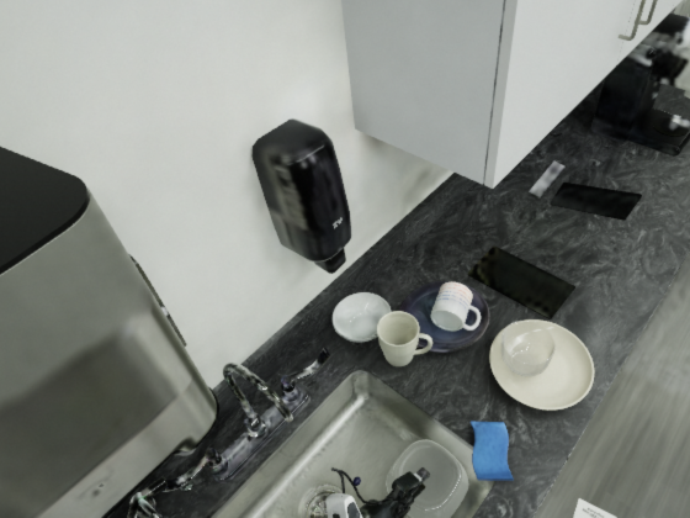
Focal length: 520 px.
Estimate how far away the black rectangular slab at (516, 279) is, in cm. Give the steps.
Physical size ≈ 24.2 cm
Opposite edges: (479, 261), (563, 303)
Apparent size = sqrt((563 - 479)^2 + (303 - 261)^2) = 94 px
Depth = focal length * physical size / apparent size = 520 * 24.2 / 94 = 133.9 cm
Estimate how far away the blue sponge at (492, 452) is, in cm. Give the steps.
Physical size ≈ 11.6 cm
Opposite edges: (491, 422), (493, 480)
Apparent size = sqrt((493 - 491)^2 + (480 - 422)^2) = 58 px
Depth = focal length * physical size / apparent size = 520 * 11.6 / 58 = 104.0 cm
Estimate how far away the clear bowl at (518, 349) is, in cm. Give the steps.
Physical size ≈ 12.3 cm
Opposite edges: (528, 320), (528, 376)
Apparent size = 376 - 320 = 56 px
Depth = focal length * physical size / apparent size = 520 * 12.3 / 56 = 114.2 cm
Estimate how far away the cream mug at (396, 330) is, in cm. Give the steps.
Physical size ≈ 10.9 cm
Opposite edges: (386, 313), (412, 355)
Apparent size = sqrt((412 - 386)^2 + (355 - 313)^2) = 49 px
Depth = focal length * physical size / apparent size = 520 * 10.9 / 49 = 115.7 cm
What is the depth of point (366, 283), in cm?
135.6
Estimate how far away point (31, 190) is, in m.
0.50
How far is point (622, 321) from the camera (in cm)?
125.3
